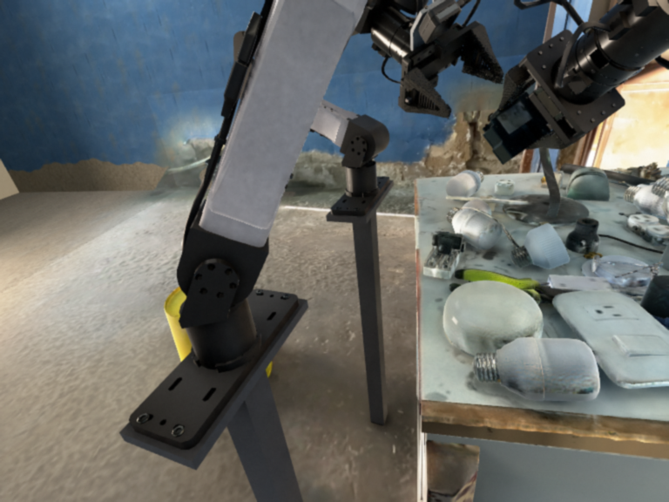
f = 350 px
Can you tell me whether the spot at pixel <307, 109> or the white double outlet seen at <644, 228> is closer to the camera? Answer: Of the spot at pixel <307, 109> and the white double outlet seen at <644, 228>, the shallower in depth is the spot at pixel <307, 109>.
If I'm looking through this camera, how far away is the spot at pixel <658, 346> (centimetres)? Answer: In this image, the depth of the spot at pixel <658, 346> is roughly 28.9 centimeters.
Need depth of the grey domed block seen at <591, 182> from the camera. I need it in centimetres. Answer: The grey domed block seen at <591, 182> appears at a camera distance of 60.4 centimeters.
